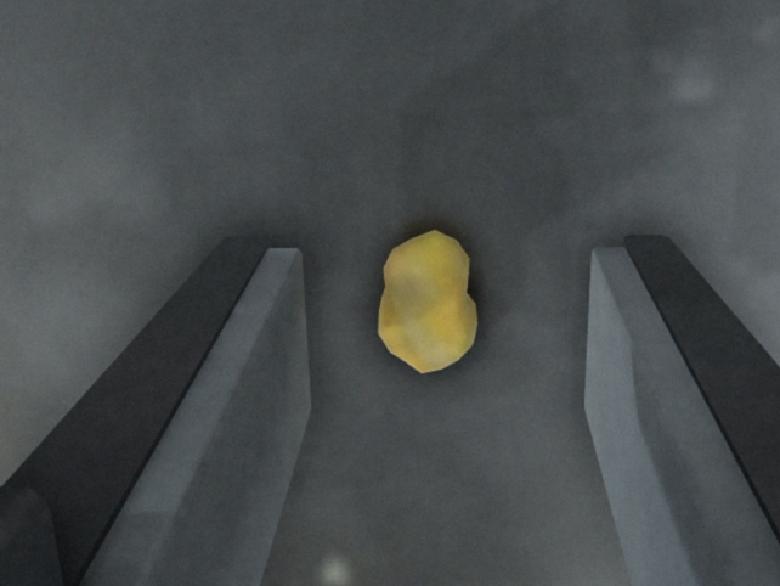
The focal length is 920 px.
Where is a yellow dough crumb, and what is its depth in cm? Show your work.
Pixel: (430, 315)
Endpoints: (414, 237), (434, 370)
Size in pixels = sqrt((434 - 414)**2 + (370 - 237)**2) = 134 px
Actual size ~ 1.5 cm
Distance from the camera = focal length * actual size / size in pixels = 920 * 1.5 / 134 = 10.3 cm
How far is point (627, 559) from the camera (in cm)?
6.9
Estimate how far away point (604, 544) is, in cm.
11.4
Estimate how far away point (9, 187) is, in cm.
9.8
